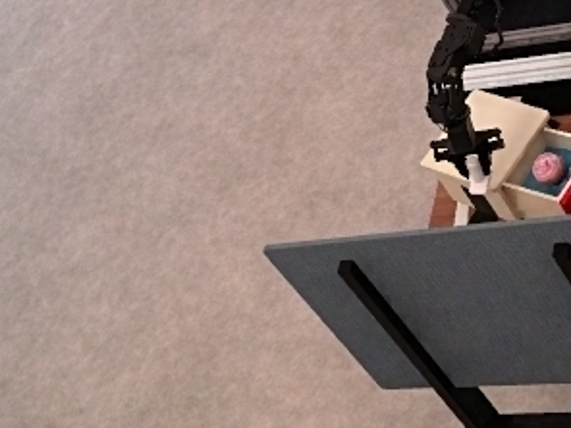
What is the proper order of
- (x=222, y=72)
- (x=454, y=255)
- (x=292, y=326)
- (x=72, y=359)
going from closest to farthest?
(x=454, y=255)
(x=292, y=326)
(x=72, y=359)
(x=222, y=72)

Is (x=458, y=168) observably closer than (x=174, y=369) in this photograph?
Yes

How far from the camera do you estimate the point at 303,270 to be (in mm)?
2172

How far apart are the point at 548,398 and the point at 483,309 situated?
84.1 centimetres

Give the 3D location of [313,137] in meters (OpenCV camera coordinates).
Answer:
(0.065, -0.176, 3.651)

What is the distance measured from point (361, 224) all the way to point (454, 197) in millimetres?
1021

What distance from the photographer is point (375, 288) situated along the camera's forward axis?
7.086 ft

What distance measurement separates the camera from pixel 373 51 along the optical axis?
3726 mm

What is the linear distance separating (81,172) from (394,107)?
87.4cm

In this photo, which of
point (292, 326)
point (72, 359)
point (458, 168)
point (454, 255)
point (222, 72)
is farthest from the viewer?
point (222, 72)

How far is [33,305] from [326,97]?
0.858 metres

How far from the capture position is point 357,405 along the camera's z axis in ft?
10.283

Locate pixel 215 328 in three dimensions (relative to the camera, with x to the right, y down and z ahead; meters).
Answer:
(-0.153, 0.250, 3.447)

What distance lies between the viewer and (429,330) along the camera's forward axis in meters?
2.229

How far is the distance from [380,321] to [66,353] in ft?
5.175

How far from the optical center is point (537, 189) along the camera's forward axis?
2289 mm

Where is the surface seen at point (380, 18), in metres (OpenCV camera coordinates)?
(0.229, -0.469, 3.782)

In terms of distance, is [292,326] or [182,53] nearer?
[292,326]

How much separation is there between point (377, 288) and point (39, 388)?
5.322 feet

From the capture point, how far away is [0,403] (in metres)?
3.637

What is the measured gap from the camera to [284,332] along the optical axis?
10.965ft

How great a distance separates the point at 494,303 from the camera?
2.125 metres

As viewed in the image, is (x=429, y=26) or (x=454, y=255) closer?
(x=454, y=255)
